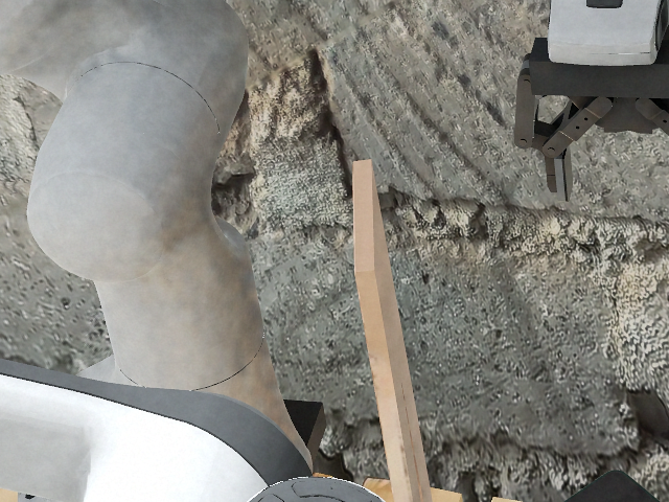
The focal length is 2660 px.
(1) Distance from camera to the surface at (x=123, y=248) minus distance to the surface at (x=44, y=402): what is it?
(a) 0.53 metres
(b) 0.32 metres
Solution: a
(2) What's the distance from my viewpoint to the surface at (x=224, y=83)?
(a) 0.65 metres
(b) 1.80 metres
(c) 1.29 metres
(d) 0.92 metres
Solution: b
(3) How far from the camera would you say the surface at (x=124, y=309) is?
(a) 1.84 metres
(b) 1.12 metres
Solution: a
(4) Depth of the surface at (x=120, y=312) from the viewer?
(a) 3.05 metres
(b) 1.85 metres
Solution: b
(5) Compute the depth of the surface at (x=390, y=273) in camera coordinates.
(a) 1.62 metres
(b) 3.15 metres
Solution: a
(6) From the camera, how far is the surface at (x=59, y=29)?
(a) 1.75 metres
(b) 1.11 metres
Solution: a
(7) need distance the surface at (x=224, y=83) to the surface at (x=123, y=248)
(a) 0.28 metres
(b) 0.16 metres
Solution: b
